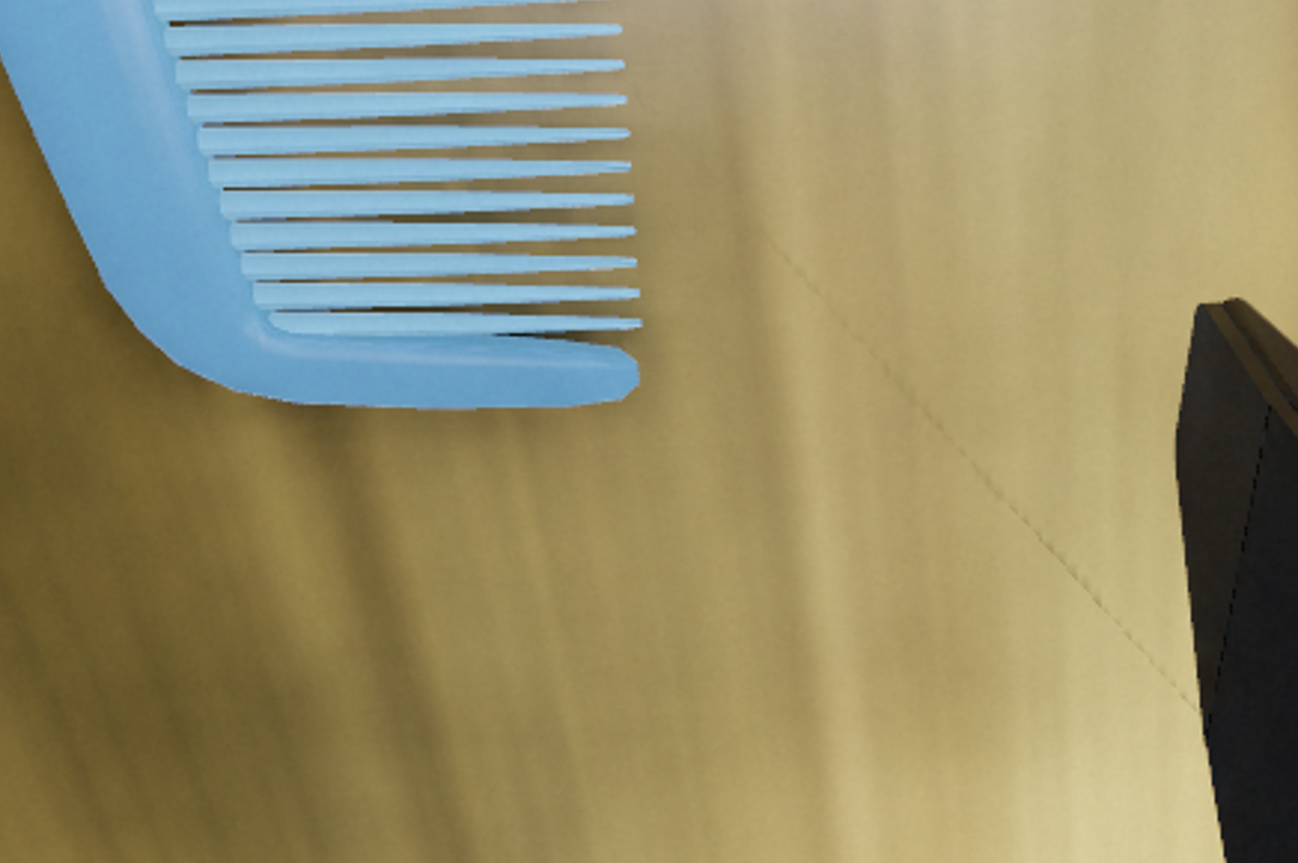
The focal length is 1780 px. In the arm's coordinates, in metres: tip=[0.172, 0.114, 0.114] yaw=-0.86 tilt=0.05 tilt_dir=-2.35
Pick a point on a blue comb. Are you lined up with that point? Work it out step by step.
Blue comb: at (132, 156)
Going straight down, the gripper lands at: (589, 225)
Error right in the picture: about -0.037 m
Error up in the picture: about 0.009 m
Picture right, in the arm's axes = (cos(yaw), sin(yaw)) = (cos(-0.86), sin(-0.86)) = (0.652, -0.758)
Picture up, in the arm's axes = (-sin(yaw), cos(yaw)) = (0.758, 0.652)
Move = error right * picture right + error up * picture up = -0.037 * (0.652, -0.758) + 0.009 * (0.758, 0.652) = (-0.017, 0.034) m
Target = tip + move = (0.172, 0.114) + (-0.017, 0.034) = (0.155, 0.148) m
Length of the move = sqrt((-0.017)^2 + 0.034^2) = 0.038 m
Lined up (within 0.02 m)? 0.038 >= 0.02, so no
